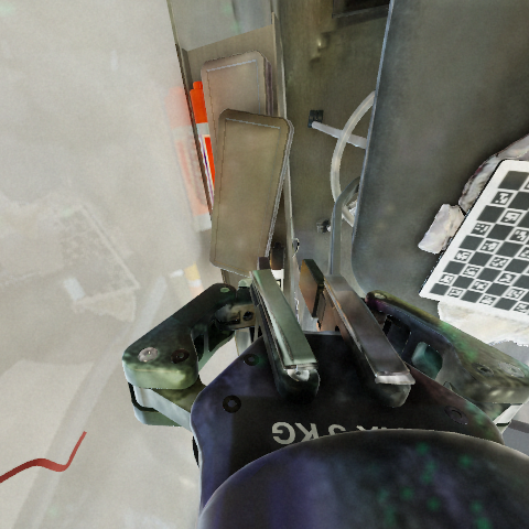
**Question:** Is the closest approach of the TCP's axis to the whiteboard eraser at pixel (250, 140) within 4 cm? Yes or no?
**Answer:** no

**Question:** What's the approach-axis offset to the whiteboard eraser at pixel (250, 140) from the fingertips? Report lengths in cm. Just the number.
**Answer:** 3.9

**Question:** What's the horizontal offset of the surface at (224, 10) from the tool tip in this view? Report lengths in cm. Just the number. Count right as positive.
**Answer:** -5.5

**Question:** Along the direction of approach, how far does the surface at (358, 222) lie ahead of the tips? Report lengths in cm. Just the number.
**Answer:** 21.6

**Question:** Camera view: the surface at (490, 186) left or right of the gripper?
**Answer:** right

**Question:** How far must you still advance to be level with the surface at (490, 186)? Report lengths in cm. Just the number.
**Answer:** 14.5

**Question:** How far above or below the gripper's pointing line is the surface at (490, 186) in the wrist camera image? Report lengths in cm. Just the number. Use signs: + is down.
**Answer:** -3.8

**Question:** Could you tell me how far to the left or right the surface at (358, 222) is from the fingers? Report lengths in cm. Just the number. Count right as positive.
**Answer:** 14.6

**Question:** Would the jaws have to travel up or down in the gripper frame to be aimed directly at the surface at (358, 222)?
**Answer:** down

